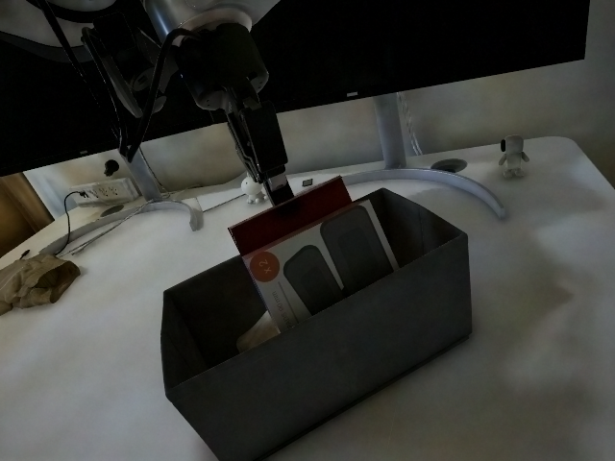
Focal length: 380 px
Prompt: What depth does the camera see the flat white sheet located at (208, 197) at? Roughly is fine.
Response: Maybe 94 cm.

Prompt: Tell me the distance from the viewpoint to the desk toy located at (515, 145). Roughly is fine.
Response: 62 cm from the camera.

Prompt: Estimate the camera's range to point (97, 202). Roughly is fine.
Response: Its depth is about 112 cm.

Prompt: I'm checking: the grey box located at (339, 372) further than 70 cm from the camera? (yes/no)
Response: no

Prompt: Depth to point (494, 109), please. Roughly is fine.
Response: I'd estimate 76 cm.

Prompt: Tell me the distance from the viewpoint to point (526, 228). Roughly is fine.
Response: Depth: 53 cm.

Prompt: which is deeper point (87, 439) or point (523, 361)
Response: That's point (87, 439).

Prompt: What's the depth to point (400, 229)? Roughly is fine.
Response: Depth: 46 cm.

